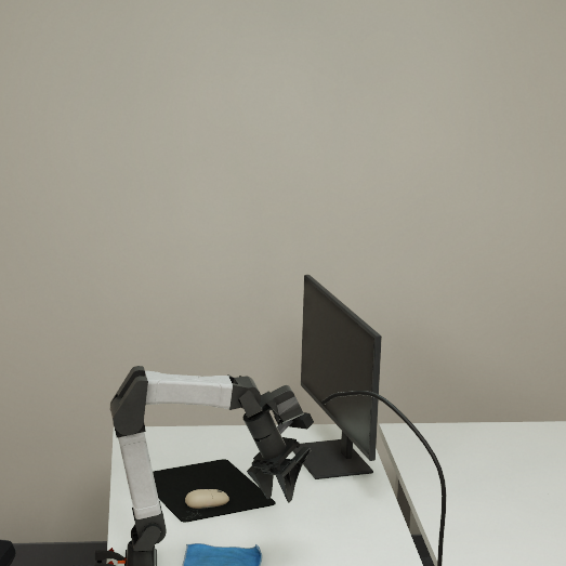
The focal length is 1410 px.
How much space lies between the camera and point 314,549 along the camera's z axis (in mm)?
3196

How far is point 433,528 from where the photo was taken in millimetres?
3311

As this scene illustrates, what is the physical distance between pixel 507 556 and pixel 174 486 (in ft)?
2.773

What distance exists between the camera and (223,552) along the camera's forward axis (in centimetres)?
316.3

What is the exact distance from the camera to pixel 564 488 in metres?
3.548

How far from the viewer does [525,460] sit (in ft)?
12.189

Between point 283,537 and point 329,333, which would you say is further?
point 329,333

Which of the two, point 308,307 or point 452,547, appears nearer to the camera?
point 452,547

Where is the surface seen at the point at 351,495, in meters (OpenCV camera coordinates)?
(0.169, 0.525, 3.480)

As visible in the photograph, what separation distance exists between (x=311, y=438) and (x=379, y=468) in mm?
254

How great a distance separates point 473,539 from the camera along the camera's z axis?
10.702 feet

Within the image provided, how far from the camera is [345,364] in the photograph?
138.88 inches

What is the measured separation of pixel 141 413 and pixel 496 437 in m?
1.302

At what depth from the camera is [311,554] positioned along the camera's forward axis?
3170 millimetres

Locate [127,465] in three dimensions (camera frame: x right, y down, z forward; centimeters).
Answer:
(-32.7, 38.4, 296.3)

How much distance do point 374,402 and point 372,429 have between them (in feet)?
0.228

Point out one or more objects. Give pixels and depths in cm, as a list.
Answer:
- blue cloth (229, 556): 314.3 cm
- beige mouse (203, 496): 337.8 cm
